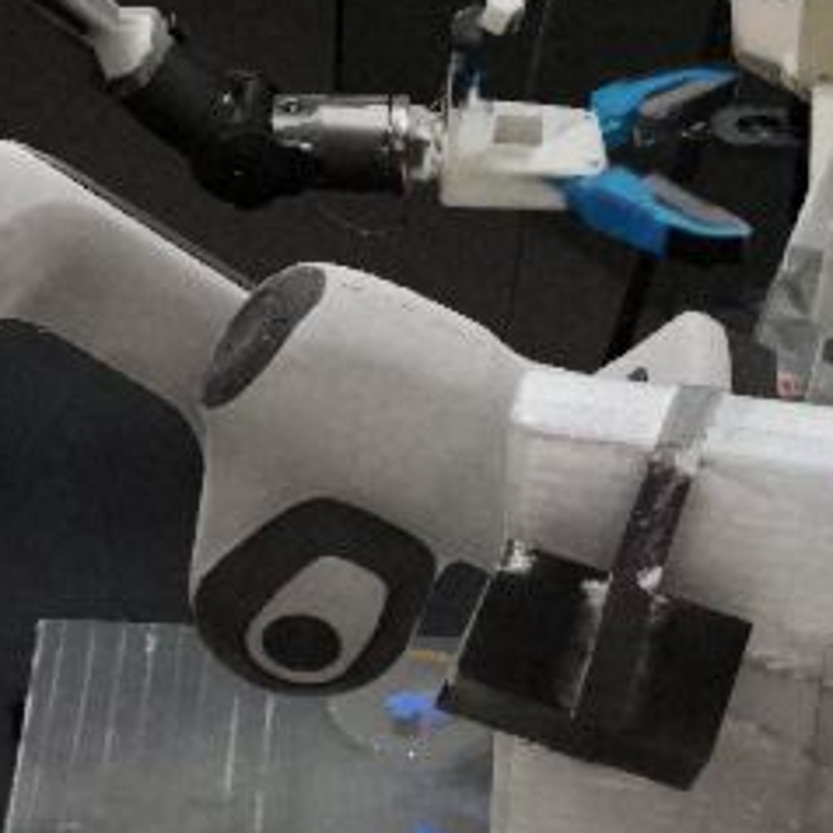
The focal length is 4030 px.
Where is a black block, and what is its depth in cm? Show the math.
Position in the image: (519, 673)
Opposite edges: (494, 730), (556, 556)
Size in the image = √((556 − 494)² + (730 − 556)²) = 185 px
Actual size ≈ 7.2 cm
Distance = focal length × actual size / size in the image = 4030 × 7.2 / 185 = 156.8 cm
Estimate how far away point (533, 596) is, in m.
1.473
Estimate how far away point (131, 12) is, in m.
2.386
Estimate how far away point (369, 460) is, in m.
1.577
